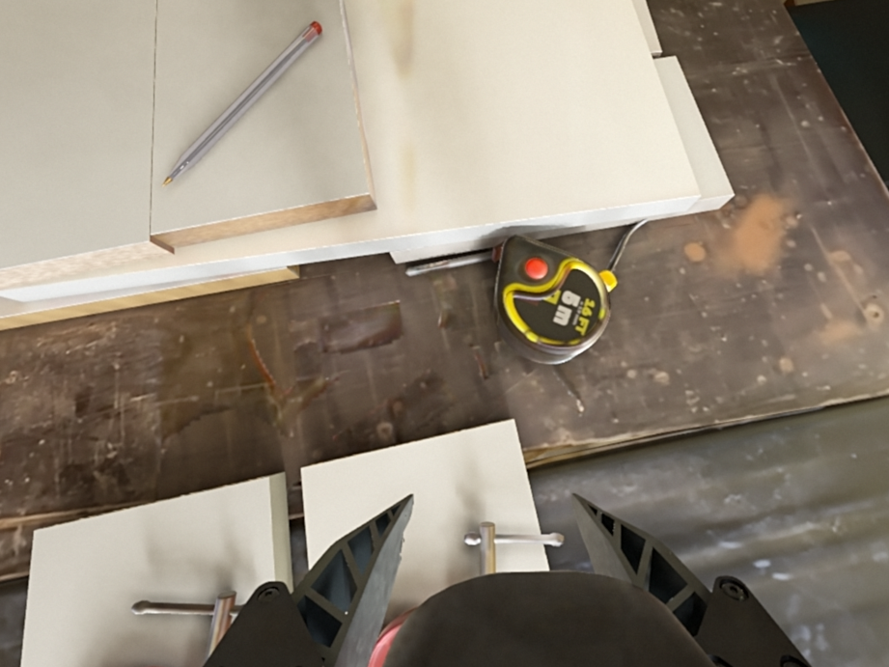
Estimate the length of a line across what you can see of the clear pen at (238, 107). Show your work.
Actual size ≈ 14.2 cm
Edge pixels: (162, 186), (320, 24)
Size in pixels = √((320 - 162)² + (186 - 24)²) = 226 px
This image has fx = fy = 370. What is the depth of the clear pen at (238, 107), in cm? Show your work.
Distance = focal length · actual size / size in pixels = 370 · 14.2 / 226 = 23.2 cm
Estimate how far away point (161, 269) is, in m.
0.221
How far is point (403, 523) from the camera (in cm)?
13.4
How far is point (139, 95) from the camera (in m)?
0.233
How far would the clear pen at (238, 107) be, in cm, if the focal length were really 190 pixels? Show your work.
Distance = focal length · actual size / size in pixels = 190 · 14.2 / 226 = 11.9 cm
